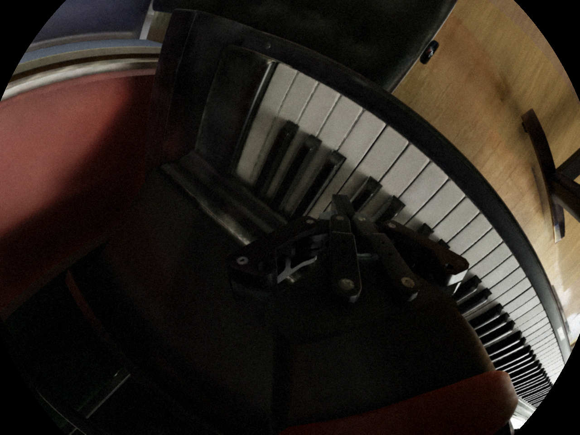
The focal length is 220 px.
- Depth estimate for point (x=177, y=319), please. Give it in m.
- Looks like 0.189 m.
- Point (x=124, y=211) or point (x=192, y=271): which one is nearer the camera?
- That would be point (x=192, y=271).
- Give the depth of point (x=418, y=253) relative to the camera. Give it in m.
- Point (x=418, y=253) sits about 0.104 m away.
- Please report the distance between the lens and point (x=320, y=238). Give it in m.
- Estimated at 0.121 m.
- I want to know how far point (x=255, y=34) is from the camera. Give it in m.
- I'd estimate 0.176 m.
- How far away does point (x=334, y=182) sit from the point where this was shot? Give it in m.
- It's roughly 0.205 m from the lens.
